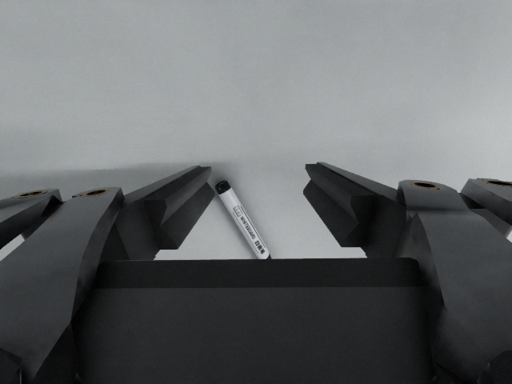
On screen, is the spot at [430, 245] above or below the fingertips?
In the photo, the spot at [430, 245] is below the fingertips.
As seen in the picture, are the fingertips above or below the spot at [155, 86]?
The fingertips appear below the spot at [155, 86] in the picture.
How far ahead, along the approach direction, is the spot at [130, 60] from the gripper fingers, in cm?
About 4 cm, forward only.
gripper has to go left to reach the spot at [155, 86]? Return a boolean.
true
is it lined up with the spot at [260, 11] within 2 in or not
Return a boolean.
false
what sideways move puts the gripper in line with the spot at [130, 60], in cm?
Maybe 10 cm left.
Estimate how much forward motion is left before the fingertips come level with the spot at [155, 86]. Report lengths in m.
The spot at [155, 86] is 0.04 m ahead.
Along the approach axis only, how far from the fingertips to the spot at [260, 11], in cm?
Roughly 7 cm.
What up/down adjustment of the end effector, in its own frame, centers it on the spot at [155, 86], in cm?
It's 7 cm up.
